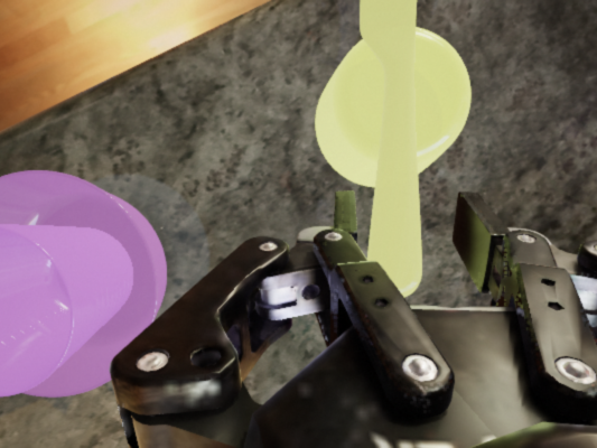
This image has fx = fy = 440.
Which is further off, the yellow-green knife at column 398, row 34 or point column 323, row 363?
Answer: The yellow-green knife at column 398, row 34
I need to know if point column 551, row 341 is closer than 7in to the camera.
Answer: Yes
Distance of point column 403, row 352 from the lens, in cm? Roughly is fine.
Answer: 8cm
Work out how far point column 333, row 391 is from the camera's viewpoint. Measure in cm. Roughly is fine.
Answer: 8cm
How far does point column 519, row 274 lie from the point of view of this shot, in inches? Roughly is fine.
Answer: 4in
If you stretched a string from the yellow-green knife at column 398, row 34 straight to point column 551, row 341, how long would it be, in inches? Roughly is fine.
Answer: 5in
